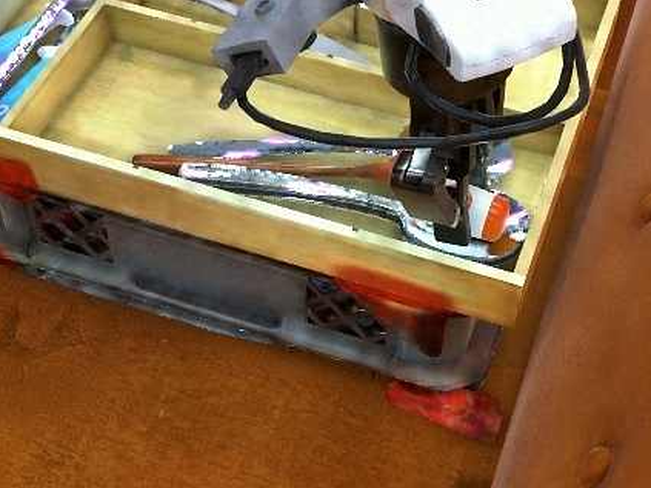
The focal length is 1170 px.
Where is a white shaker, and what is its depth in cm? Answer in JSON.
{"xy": [485, 219], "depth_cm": 72.4}
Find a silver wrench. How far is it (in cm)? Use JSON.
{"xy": [50, 17], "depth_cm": 87.1}
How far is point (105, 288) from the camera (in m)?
0.868
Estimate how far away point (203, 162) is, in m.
0.794
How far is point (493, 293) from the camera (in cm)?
71.8
